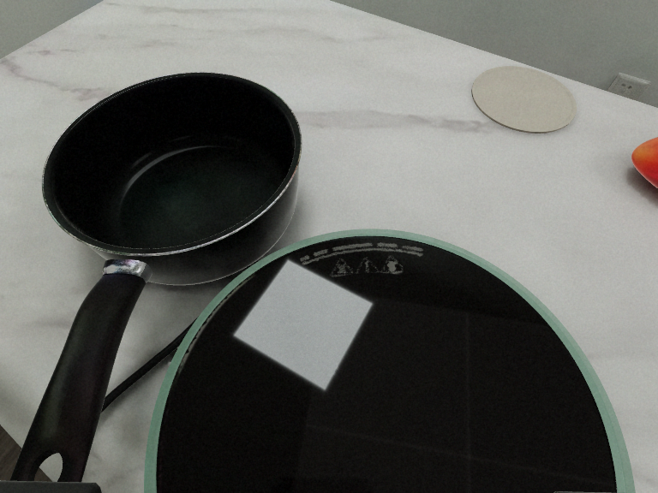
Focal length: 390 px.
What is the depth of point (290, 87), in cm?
47.9
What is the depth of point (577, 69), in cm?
114.3
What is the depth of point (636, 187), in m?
0.402
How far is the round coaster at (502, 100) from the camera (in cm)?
45.3
